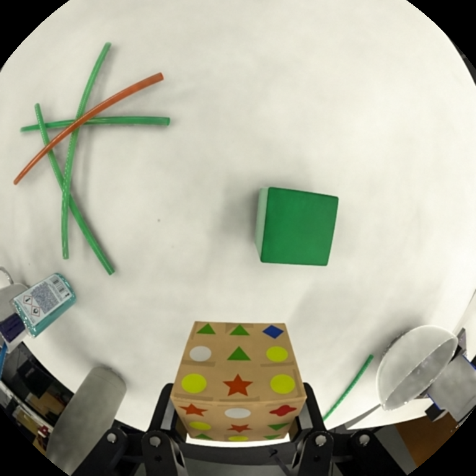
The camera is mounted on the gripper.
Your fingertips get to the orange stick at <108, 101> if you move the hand 113 millimeters to the left, 187 millimeters up and 74 millimeters forward.
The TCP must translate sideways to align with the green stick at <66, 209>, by 176 millimeters to the left.
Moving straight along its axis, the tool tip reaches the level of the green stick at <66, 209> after 81 millimeters.
